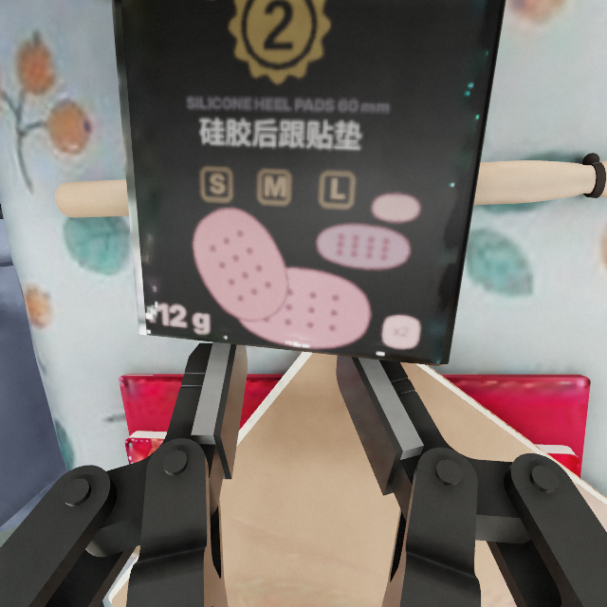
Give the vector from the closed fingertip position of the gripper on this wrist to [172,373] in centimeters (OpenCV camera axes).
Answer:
(-6.4, 1.8, 8.7)

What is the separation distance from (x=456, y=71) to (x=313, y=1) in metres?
0.030

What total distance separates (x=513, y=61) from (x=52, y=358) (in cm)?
25.0

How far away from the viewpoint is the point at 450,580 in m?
0.068

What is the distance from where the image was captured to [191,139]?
89 millimetres

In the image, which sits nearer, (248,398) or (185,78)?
(185,78)

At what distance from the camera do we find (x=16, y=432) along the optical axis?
0.400 meters

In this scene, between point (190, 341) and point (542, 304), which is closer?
point (542, 304)

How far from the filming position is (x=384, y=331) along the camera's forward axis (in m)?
0.094

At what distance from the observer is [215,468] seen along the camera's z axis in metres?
0.096

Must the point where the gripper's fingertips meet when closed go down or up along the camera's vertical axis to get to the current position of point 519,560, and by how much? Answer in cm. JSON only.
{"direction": "down", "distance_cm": 4.0}

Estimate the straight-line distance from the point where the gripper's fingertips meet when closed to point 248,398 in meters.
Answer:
0.085

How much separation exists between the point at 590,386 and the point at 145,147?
0.190m

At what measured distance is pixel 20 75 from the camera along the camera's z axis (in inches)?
7.35

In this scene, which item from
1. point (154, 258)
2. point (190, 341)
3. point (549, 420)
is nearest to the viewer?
point (154, 258)

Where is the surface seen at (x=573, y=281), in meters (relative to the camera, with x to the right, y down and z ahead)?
(0.108, -0.009, 0.167)

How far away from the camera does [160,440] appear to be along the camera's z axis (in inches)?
8.14

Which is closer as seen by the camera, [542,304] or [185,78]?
[185,78]

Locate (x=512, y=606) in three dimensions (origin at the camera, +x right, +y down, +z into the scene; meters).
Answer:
(0.091, 0.132, 0.182)

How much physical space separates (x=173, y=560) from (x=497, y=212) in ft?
0.521

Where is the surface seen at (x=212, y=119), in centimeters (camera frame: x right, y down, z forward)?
(-1.9, -3.8, 8.7)

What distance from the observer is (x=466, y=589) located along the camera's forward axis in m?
0.067

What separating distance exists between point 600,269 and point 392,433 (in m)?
0.127

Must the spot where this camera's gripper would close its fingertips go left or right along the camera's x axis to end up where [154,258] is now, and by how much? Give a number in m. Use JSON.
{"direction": "left", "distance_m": 0.033}

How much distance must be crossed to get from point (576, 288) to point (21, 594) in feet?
0.632

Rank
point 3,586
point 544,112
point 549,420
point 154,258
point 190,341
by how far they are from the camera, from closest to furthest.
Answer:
point 3,586
point 154,258
point 544,112
point 549,420
point 190,341

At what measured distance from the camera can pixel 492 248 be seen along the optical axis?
17.0 centimetres
